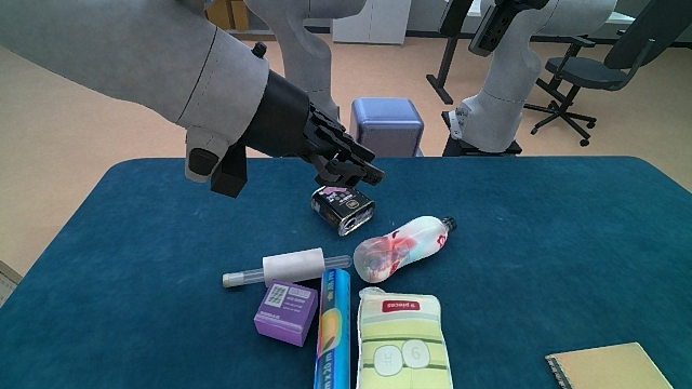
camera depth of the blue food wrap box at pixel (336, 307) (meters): 0.42
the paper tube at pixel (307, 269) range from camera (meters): 0.47
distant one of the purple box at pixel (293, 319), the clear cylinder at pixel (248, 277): clear cylinder
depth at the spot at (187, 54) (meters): 0.21
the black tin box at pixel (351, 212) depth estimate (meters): 0.55
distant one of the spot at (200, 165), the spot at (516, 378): spot at (516, 378)
